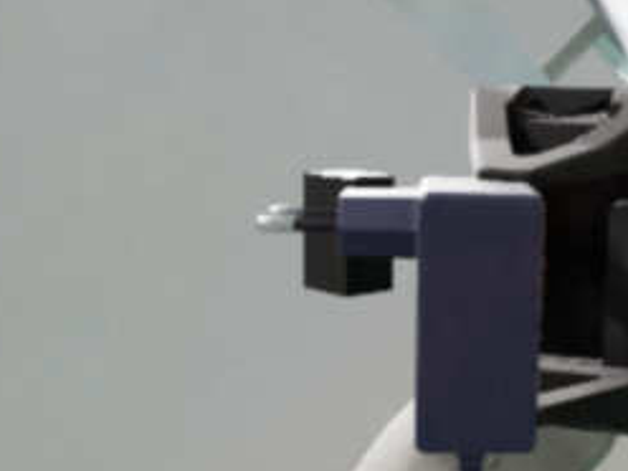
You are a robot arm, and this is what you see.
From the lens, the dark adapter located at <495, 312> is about 236 millimetres away.
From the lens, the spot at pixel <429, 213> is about 234 millimetres away.
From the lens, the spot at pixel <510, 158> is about 272 millimetres away.
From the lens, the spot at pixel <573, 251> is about 351 millimetres away.
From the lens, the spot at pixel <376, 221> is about 241 millimetres away.
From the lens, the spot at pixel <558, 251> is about 354 millimetres away.
